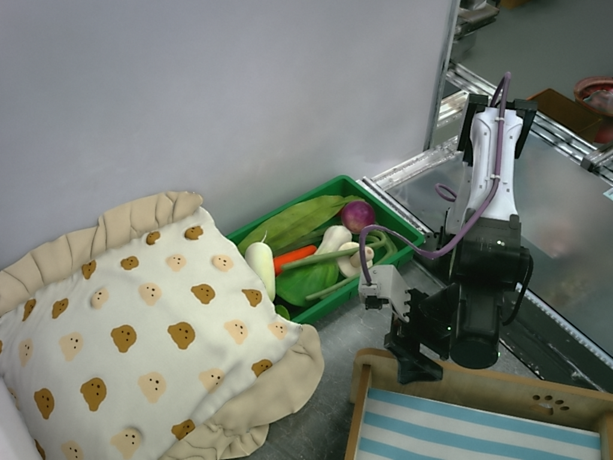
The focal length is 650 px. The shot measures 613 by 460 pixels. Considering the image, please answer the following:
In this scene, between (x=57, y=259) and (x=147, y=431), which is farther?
(x=57, y=259)

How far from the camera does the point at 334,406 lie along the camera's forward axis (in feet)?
3.491

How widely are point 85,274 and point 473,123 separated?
63.7 centimetres

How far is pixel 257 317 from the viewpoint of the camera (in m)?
1.029

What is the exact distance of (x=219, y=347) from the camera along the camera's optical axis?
96.9cm

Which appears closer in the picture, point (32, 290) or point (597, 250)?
point (32, 290)

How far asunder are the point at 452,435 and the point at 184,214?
0.581 meters

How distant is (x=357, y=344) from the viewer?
3.771 ft

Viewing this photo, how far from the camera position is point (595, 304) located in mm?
1210

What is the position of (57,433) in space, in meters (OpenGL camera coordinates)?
(-0.354, -0.289, -0.920)

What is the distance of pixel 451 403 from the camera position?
1002 mm

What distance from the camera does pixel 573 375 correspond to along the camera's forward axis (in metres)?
1.104

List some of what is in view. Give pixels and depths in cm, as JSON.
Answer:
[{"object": "green beans", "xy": [321, 257], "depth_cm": 119.1}, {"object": "purple onion", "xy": [362, 214], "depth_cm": 126.3}]

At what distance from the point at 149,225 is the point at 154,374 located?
0.287 metres

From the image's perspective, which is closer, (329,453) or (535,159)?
(329,453)

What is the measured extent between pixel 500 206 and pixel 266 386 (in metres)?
0.454

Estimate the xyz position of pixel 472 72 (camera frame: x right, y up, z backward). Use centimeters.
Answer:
(45.1, 43.0, -176.4)

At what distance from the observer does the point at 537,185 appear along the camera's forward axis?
1.440 m
